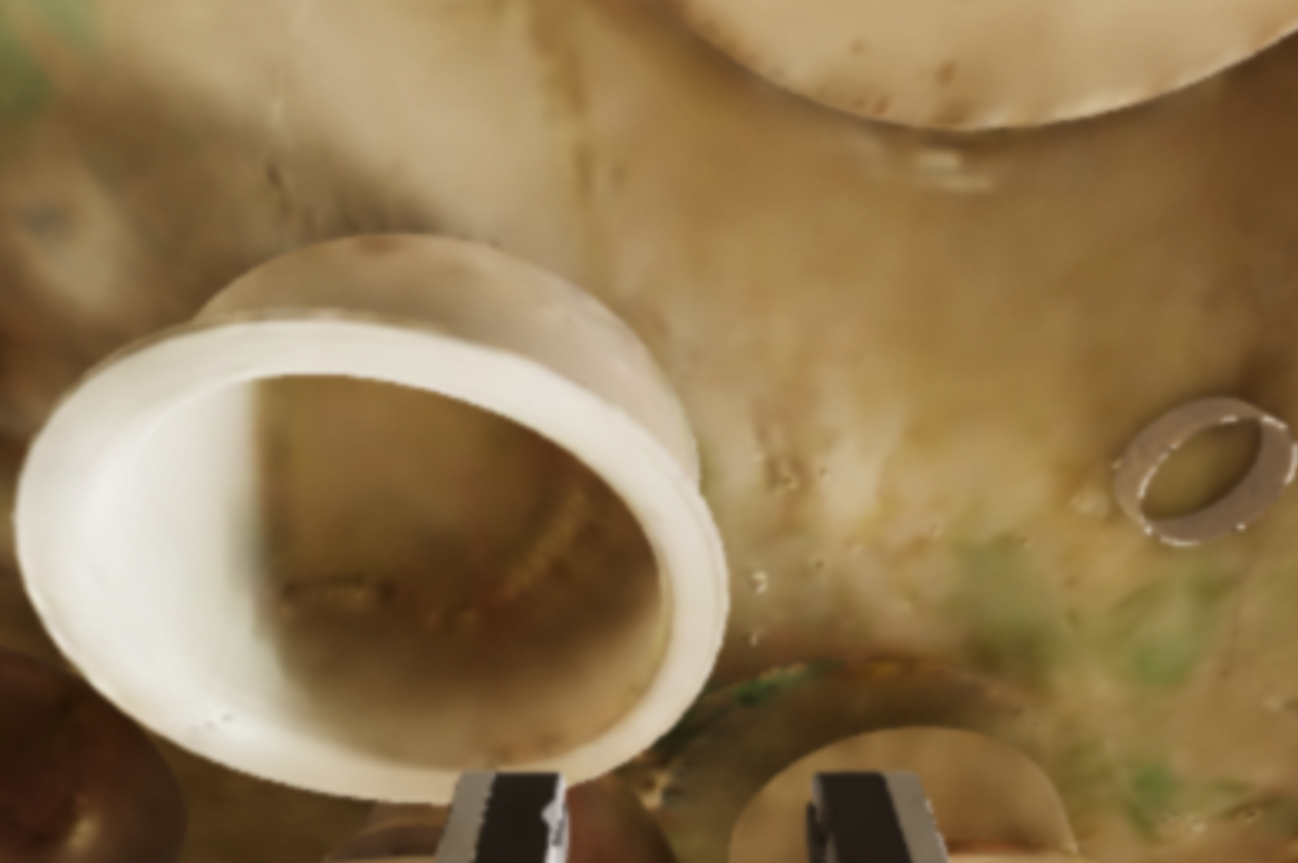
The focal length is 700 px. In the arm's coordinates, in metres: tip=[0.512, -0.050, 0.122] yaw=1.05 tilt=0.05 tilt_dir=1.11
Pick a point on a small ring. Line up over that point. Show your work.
Small ring: at (1282, 449)
Going straight down, the gripper lands at: (670, 590)
Gap right in the image ≈ 0.189 m
Gap up in the image ≈ -0.007 m, ignoring height (the point only appears above the landing spot because of the viewpoint)
Image right, in the arm's axes = (cos(yaw), sin(yaw)) = (cos(1.05), sin(1.05)) = (0.498, 0.867)
Image up, in the arm's axes = (-sin(yaw), cos(yaw)) = (-0.867, 0.498)
Move = gap right × image right + gap up × image up = 0.189 × (0.498, 0.867) + (-0.007) × (-0.867, 0.498) = (0.100, 0.160) m
Goal = tip + move = (0.512, -0.050) + (0.100, 0.160) = (0.612, 0.110) m
Distance to move = √(0.100² + 0.160²) = 0.189 m
Lined up before the move (within 0.02 m)? 0.189 ≥ 0.02, so no
